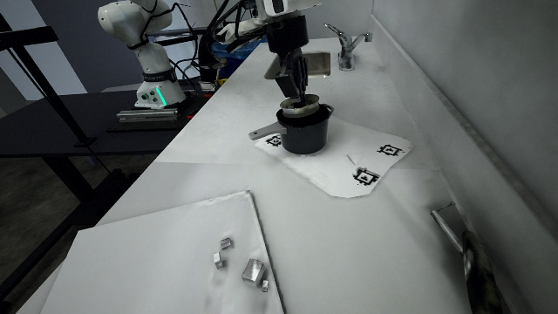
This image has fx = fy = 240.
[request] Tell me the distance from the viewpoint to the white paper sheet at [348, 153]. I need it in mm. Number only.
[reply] 520
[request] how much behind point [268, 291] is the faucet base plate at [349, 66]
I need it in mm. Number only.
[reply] 628
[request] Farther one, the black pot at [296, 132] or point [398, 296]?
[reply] black pot at [296, 132]
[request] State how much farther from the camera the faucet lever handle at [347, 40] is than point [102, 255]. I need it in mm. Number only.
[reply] 585
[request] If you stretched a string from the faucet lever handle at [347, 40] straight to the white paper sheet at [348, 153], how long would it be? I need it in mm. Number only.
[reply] 641
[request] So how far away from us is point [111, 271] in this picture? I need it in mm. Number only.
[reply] 348
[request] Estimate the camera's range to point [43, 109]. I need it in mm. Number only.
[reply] 1332
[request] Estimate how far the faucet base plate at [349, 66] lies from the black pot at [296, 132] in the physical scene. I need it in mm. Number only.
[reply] 584
